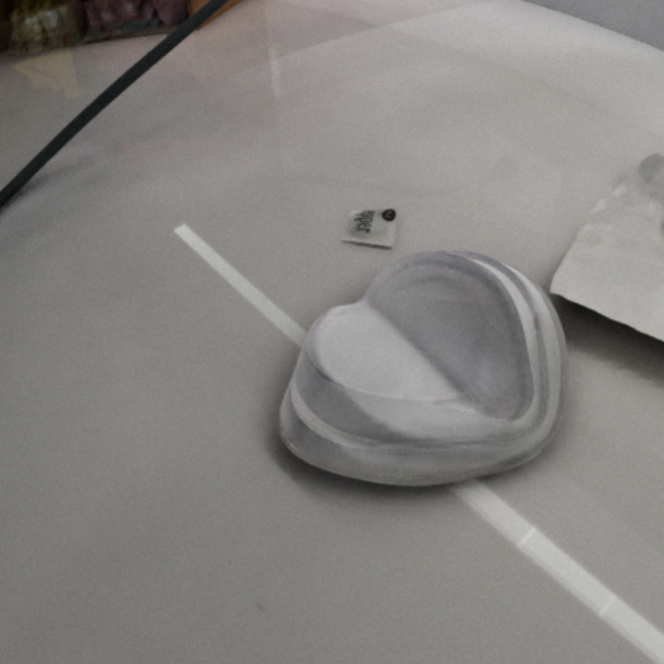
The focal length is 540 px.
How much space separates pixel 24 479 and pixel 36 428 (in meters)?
0.022

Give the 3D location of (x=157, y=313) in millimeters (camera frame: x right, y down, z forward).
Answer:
(-74, -8, 221)

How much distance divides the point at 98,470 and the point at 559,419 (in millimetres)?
156

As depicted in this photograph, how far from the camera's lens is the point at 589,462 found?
160 millimetres

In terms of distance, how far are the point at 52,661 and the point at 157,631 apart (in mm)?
38

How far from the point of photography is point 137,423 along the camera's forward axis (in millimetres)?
186

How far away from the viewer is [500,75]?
363mm

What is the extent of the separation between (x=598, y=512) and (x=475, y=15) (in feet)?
1.655

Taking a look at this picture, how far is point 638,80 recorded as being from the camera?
366 mm

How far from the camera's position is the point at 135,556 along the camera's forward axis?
153mm

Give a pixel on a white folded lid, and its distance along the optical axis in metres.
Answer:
(464, 394), 0.173 metres

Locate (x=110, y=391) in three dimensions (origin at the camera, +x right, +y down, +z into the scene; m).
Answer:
(-0.085, 0.022, 0.196)

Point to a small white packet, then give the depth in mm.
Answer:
[374, 226], 241 mm

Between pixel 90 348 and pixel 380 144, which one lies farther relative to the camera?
pixel 380 144

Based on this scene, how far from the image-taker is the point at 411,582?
142 millimetres

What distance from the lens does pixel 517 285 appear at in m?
0.172

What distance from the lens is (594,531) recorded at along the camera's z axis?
0.144m

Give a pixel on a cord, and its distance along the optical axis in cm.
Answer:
(65, 136), 29.9 cm

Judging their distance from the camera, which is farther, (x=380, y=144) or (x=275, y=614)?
(x=380, y=144)

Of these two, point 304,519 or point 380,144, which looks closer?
point 304,519
